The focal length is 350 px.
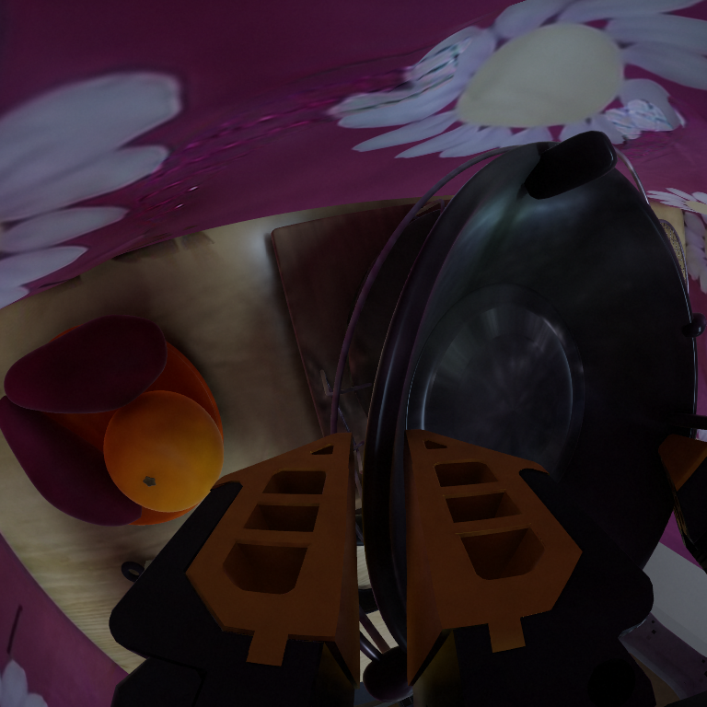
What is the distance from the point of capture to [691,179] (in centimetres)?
19.5

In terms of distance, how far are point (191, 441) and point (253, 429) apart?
0.231 ft

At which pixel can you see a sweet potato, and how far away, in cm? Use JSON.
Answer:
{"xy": [88, 382], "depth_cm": 14.4}

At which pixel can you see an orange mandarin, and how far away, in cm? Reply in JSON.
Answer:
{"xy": [174, 446], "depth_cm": 16.3}

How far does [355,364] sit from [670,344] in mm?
205

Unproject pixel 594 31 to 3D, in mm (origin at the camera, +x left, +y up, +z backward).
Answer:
(-85, 114, -67)

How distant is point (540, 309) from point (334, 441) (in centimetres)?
17.1

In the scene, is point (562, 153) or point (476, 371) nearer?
point (562, 153)

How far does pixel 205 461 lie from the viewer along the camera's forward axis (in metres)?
0.177

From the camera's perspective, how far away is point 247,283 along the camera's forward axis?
21.7 centimetres

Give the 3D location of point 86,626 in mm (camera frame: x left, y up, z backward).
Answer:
(283, -290, -219)

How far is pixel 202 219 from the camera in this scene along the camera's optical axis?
0.620ft

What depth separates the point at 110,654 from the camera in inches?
9.19

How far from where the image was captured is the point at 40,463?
0.479ft

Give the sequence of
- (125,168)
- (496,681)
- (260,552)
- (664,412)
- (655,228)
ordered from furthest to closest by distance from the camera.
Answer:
(664,412) → (655,228) → (125,168) → (260,552) → (496,681)

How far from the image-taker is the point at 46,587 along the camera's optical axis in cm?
19.9

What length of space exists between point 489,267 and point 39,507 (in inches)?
14.42

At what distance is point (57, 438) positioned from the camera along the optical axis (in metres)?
0.160

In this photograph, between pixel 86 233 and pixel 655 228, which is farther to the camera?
pixel 655 228

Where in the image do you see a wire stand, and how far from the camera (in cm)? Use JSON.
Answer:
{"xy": [344, 349], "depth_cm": 10.9}
